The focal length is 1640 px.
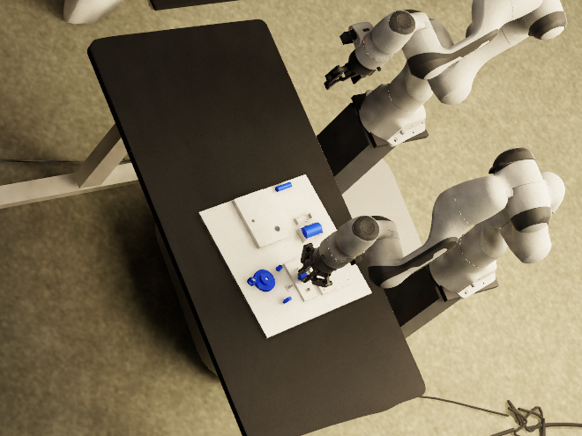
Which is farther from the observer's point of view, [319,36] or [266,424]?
[319,36]

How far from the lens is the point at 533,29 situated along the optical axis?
172.08 inches

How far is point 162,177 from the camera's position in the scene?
4363mm

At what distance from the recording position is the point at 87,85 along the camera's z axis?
5395 mm

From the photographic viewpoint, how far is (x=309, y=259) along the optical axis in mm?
4336

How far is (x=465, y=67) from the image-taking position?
4.49 metres

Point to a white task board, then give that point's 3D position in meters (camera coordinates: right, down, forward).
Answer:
[257, 218], at (-0.089, 0.002, 4.426)

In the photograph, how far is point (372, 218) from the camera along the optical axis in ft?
13.61

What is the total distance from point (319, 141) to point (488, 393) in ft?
4.03

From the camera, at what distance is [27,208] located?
5.08 meters

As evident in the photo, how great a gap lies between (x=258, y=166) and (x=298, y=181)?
12.3 centimetres

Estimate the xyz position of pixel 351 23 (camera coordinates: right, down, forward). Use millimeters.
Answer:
(225, -725, 6093)

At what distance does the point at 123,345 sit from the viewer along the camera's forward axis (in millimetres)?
5029

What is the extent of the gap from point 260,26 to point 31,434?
4.455 feet

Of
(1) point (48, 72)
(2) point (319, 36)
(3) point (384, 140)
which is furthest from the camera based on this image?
(2) point (319, 36)

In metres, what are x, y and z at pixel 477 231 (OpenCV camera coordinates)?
(0.511, 0.036, 4.481)

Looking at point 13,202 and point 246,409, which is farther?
point 13,202

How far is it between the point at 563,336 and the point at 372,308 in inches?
63.23
